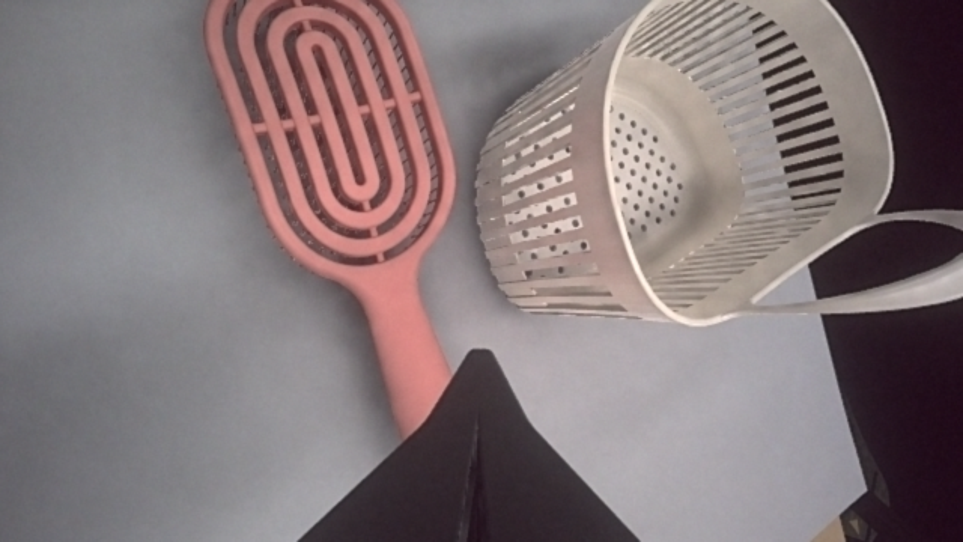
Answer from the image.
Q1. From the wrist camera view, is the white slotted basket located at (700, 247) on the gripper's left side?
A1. no

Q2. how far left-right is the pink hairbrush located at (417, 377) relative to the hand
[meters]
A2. 0.025 meters left

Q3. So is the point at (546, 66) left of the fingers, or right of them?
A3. right

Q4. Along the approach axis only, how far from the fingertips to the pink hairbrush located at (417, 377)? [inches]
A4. 2.8 inches

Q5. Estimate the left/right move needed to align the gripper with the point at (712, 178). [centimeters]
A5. 12.6 centimeters right

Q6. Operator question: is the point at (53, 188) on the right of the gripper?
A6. no

